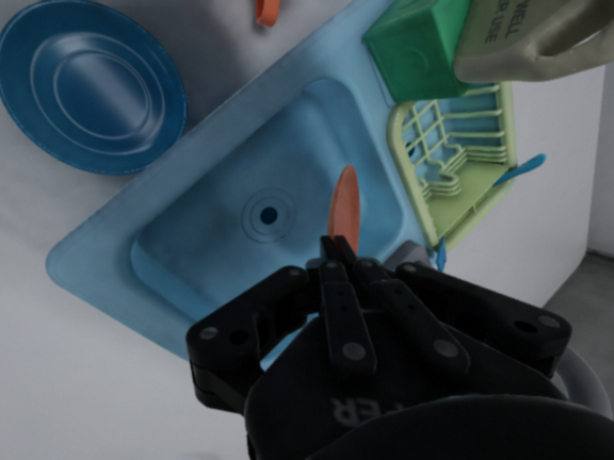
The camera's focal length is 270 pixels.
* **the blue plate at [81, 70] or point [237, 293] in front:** the blue plate at [81, 70]
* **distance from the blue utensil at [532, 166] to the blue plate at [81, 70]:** 40.9cm
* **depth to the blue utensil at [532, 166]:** 30.7cm
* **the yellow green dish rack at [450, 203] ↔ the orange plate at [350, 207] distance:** 14.7cm
